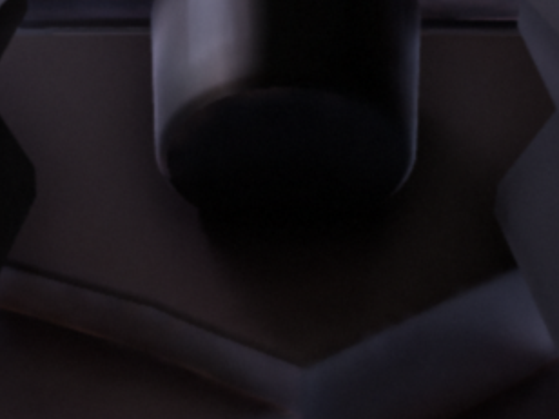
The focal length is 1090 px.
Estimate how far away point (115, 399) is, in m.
0.110
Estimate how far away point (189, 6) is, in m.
0.106
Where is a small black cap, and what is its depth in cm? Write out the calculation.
Location: (298, 49)
Edge pixels: (152, 71), (419, 71)
Size in the image = 419 − 152 = 267 px
True size ≈ 2.6 cm
Depth = focal length × true size ÷ size in the image = 1090 × 2.6 ÷ 267 = 10.6 cm
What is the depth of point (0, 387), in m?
0.111
